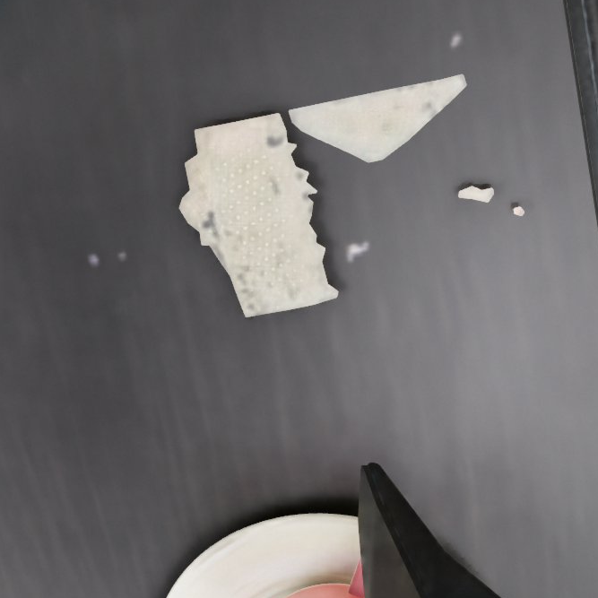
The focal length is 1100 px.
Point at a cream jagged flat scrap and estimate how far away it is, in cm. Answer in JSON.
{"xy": [252, 195], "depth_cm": 26.7}
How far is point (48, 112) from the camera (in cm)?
27.3
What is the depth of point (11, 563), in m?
0.31
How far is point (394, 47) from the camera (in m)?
0.25
